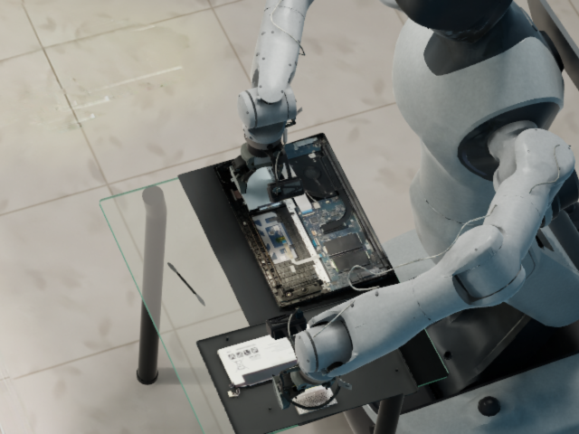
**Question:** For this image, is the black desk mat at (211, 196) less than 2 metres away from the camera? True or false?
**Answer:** false

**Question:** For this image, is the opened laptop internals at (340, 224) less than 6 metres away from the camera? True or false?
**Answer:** true

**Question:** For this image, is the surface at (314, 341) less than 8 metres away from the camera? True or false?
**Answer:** true

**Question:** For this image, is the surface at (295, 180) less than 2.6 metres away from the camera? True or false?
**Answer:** false

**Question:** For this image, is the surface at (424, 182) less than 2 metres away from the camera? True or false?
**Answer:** false

